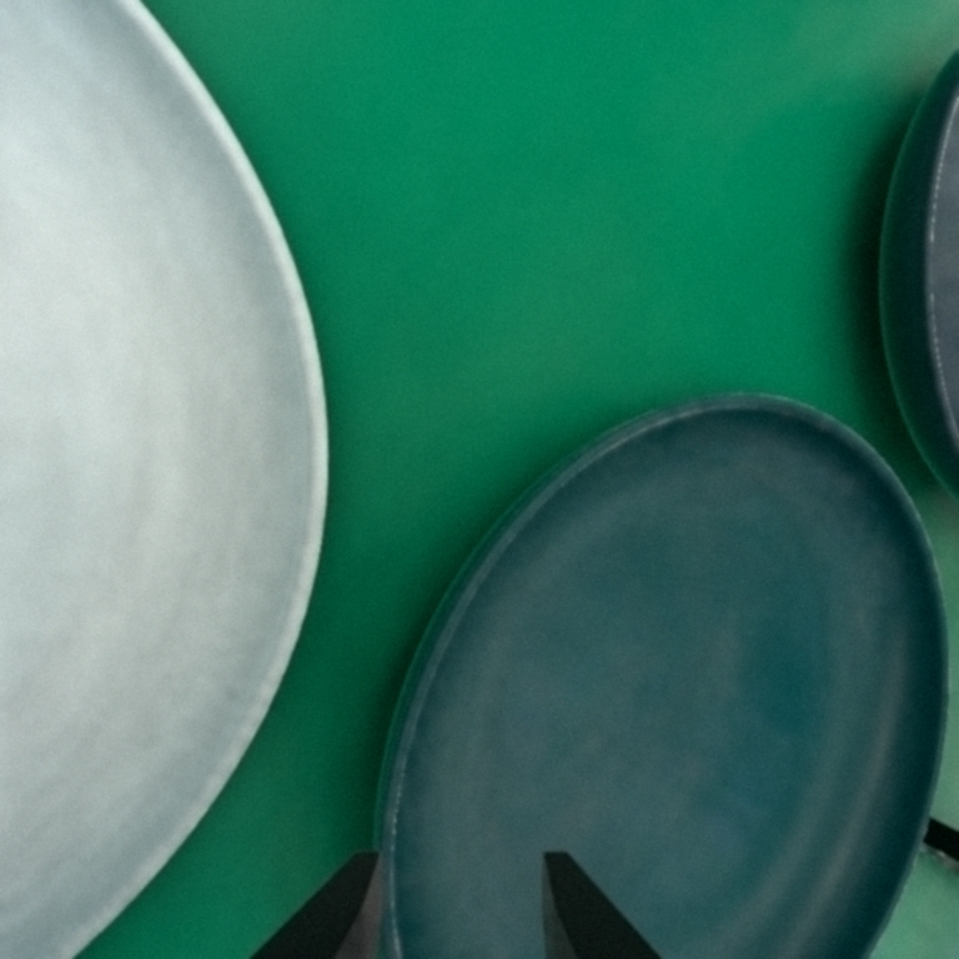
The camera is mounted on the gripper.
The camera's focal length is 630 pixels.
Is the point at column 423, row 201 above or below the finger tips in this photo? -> Above
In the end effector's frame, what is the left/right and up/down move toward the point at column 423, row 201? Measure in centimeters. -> Left 1.1cm, then up 12.2cm
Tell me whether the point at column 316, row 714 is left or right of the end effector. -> Left
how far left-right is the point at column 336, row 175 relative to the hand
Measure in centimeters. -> Left 3.0cm
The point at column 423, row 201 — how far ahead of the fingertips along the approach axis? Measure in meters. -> Approx. 0.068m
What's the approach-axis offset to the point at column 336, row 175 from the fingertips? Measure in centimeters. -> Approx. 5.9cm
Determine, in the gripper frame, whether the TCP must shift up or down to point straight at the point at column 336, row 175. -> Up
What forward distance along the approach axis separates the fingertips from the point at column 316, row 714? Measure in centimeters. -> Approx. 5.5cm
